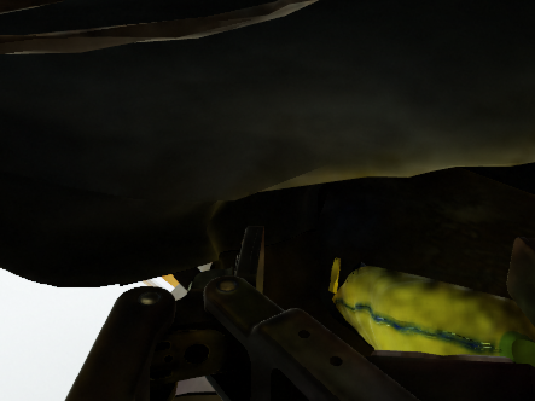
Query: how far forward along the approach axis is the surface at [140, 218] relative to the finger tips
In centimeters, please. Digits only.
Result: 4.5
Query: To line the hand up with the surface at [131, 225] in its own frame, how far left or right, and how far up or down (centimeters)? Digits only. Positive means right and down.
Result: -11.5, 1.6
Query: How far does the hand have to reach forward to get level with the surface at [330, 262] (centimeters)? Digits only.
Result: 21.3
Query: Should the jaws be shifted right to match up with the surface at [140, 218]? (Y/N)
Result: N
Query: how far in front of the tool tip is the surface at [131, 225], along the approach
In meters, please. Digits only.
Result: 0.045
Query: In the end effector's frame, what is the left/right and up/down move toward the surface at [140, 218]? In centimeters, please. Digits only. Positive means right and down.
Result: -11.0, 1.3
